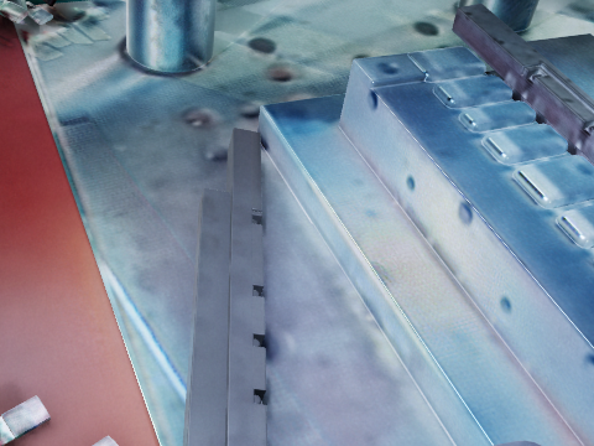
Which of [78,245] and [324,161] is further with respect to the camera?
[324,161]

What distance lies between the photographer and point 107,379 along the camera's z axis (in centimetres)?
23.6

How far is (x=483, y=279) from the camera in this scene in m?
0.254

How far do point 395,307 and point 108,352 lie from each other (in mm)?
94

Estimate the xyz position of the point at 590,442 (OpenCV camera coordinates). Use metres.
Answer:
(0.085, 0.064, 0.222)

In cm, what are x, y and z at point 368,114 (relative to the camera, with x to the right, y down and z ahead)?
(2.8, -4.3, 30.2)

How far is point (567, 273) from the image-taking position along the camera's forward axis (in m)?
0.235

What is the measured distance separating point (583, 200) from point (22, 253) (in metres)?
0.194

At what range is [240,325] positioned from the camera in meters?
0.241

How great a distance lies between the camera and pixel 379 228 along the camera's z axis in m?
0.283

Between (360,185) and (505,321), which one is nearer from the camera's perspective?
(505,321)

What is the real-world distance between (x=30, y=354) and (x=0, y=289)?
30mm

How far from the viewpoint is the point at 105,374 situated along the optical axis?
0.237 meters

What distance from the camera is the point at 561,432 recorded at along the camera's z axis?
0.748 feet

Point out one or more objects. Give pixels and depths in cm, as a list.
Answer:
- grey metal bar [220, 315]: 24.6 cm

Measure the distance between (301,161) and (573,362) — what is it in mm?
132

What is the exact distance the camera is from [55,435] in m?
0.220

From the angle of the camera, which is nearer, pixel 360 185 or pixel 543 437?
pixel 543 437
